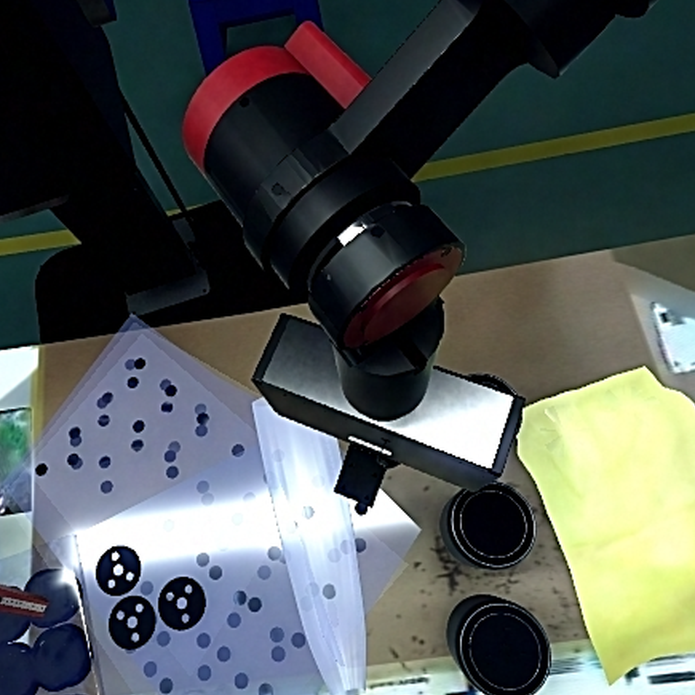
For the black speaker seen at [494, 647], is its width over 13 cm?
no
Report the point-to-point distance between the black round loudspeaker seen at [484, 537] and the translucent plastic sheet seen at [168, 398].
34.5 cm
